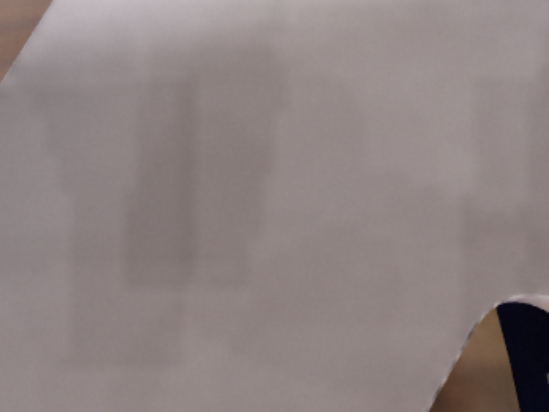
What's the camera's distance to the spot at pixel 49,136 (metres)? 0.129 m
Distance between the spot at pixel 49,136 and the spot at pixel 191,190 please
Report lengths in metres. 0.019 m
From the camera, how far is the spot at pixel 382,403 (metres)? 0.123 m
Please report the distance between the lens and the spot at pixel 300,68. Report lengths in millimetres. 130 mm
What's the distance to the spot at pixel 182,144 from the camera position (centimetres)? 12.9 cm
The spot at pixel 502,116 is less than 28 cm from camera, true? yes
